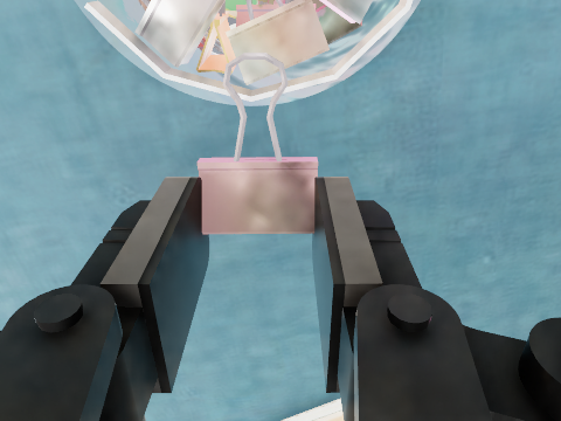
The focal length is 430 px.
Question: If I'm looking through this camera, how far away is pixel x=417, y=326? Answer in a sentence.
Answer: The distance from the camera to pixel x=417, y=326 is 47 millimeters.

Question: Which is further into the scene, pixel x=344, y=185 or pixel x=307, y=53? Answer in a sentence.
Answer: Seen from the camera, of pixel x=344, y=185 and pixel x=307, y=53 the further one is pixel x=307, y=53.

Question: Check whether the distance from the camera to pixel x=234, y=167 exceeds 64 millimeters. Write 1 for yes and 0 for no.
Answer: 1

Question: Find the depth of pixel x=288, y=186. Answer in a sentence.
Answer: Pixel x=288, y=186 is at a depth of 90 millimeters.

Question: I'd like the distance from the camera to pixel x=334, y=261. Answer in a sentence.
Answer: Relative to the camera, pixel x=334, y=261 sits at a depth of 61 millimeters.

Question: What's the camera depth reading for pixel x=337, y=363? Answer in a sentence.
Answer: From the lens, pixel x=337, y=363 is about 64 millimeters away.

